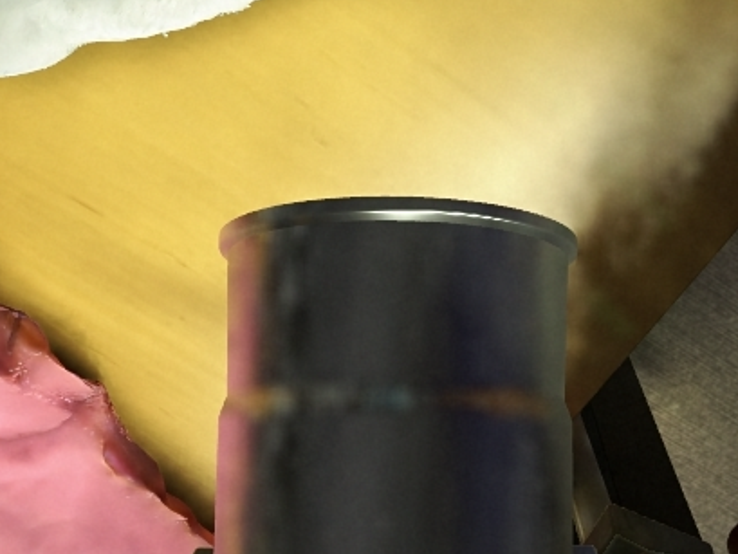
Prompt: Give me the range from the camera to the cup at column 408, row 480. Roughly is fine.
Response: Approx. 13 cm

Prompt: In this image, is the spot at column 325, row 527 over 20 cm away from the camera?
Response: No

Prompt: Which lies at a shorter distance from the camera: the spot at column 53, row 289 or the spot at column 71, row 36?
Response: The spot at column 71, row 36

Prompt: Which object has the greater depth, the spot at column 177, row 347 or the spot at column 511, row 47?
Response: The spot at column 177, row 347

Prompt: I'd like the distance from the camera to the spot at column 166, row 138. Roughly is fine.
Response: Approx. 34 cm

